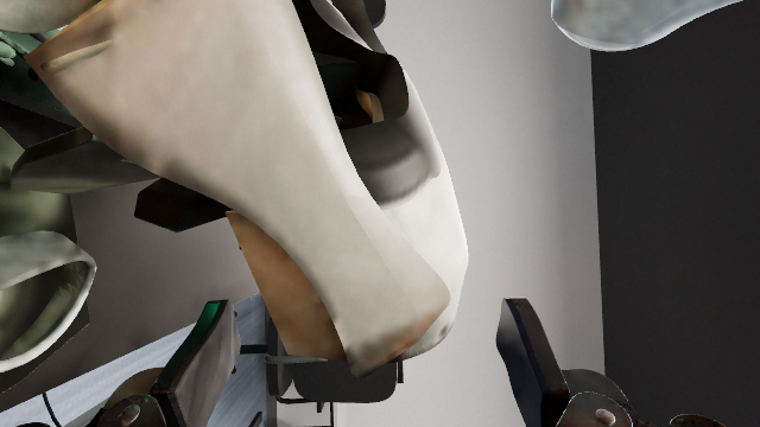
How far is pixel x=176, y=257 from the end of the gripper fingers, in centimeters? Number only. 28.7
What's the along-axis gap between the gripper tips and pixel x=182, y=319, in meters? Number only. 0.178
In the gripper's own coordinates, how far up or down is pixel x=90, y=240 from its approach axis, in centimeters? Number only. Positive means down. 3.7
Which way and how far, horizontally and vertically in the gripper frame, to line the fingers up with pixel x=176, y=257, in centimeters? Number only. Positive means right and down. (-18.2, 10.5)
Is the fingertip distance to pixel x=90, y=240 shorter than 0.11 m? No
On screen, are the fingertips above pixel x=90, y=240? No
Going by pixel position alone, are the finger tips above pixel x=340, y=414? Yes
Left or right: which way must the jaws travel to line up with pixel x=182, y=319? left
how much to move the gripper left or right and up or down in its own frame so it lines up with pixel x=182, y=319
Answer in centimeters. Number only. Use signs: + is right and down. (-18.1, 16.1)
